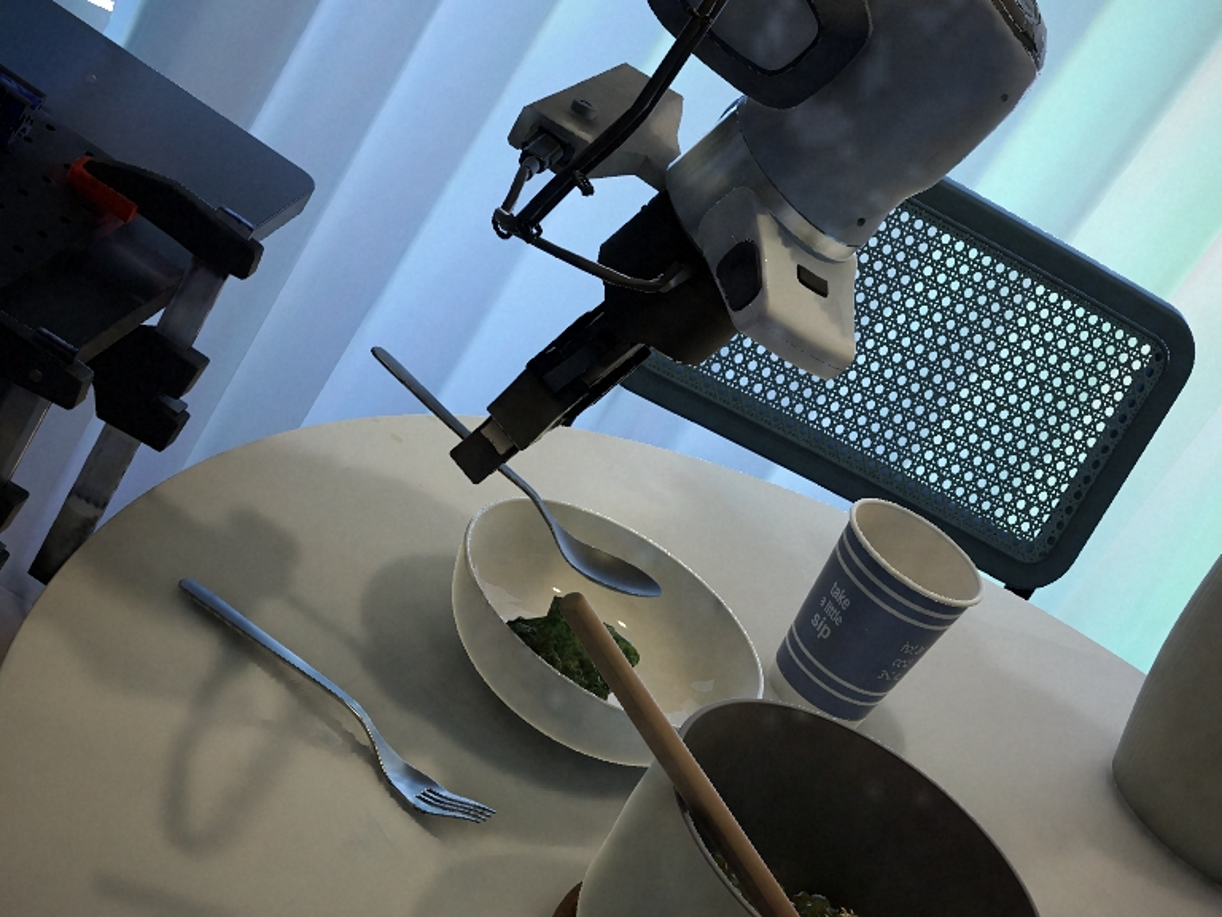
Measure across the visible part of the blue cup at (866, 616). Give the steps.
Real size: about 7.4 cm
Opposite edges: (811, 588), (928, 648)
Size in the image = sqrt((928 - 811)^2 + (648 - 588)^2) = 131 px
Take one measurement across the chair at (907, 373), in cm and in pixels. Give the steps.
Real size: about 27.0 cm
Opposite edges: (842, 498), (997, 204)
Size in the image = sqrt((997 - 842)^2 + (498 - 204)^2) = 332 px
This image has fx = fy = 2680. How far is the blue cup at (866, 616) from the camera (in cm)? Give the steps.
Distance from the camera = focal length * real size / size in the image = 2680 * 7.4 / 131 = 151.4 cm
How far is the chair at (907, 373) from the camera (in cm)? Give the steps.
Distance from the camera = focal length * real size / size in the image = 2680 * 27.0 / 332 = 218.0 cm
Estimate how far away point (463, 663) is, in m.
1.382
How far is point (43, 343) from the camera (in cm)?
117.2
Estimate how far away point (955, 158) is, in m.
1.191
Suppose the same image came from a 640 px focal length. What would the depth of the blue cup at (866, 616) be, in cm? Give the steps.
Distance from the camera = focal length * real size / size in the image = 640 * 7.4 / 131 = 36.2 cm
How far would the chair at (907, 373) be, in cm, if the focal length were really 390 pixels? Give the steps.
Distance from the camera = focal length * real size / size in the image = 390 * 27.0 / 332 = 31.7 cm
